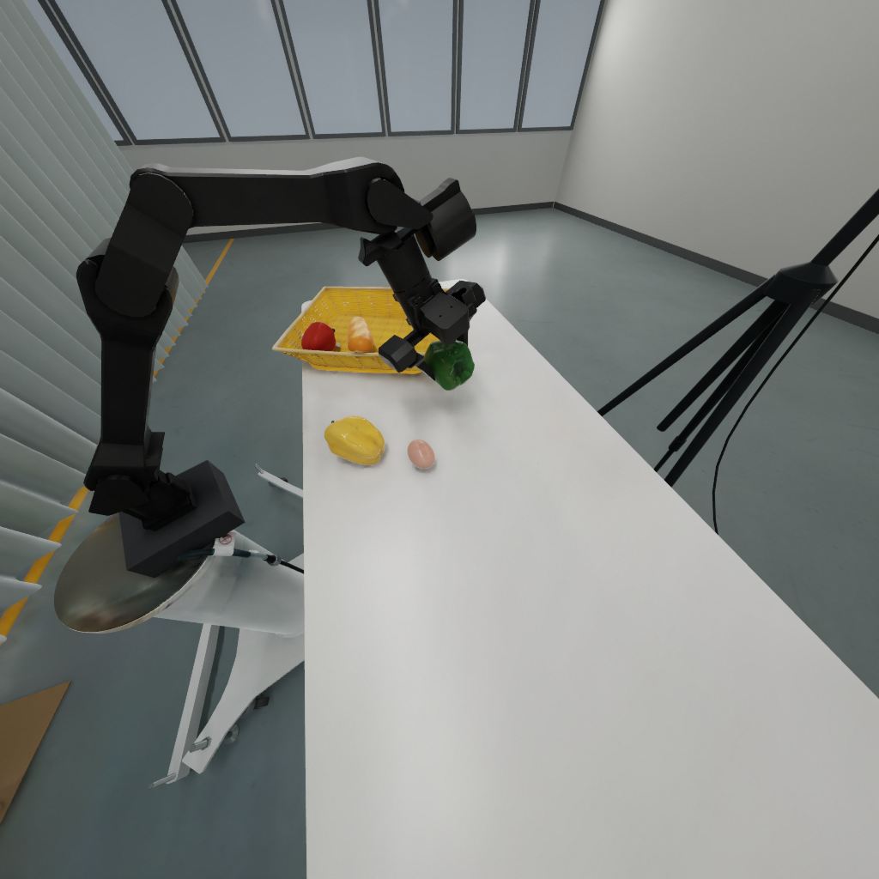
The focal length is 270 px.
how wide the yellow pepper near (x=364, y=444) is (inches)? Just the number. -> 4.1
